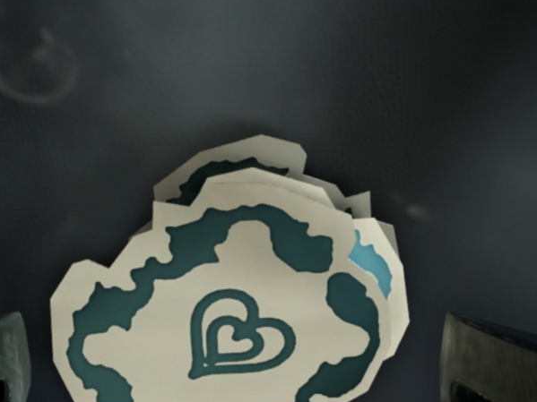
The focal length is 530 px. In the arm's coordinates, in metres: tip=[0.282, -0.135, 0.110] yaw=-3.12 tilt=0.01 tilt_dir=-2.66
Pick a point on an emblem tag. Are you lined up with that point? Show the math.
Emblem tag: pixel (266, 340)
Spot straight below the gripper: (231, 316)
Error right in the image ≈ 0.007 m
Error up in the image ≈ -0.006 m
Image right, in the arm's axes = (cos(yaw), sin(yaw)) = (cos(-3.12), sin(-3.12)) = (-1.000, -0.022)
Image up, in the arm's axes = (-sin(yaw), cos(yaw)) = (0.022, -1.000)
Move = error right × image right + error up × image up = 0.007 × (-1.000, -0.022) + (-0.006) × (0.022, -1.000) = (-0.007, 0.006) m
Target = tip + move = (0.282, -0.135) + (-0.007, 0.006) = (0.275, -0.129) m
Length of the move = √((-0.007)² + 0.006²) = 0.009 m
Lined up (within 0.02 m)? 0.009 < 0.02, so yes
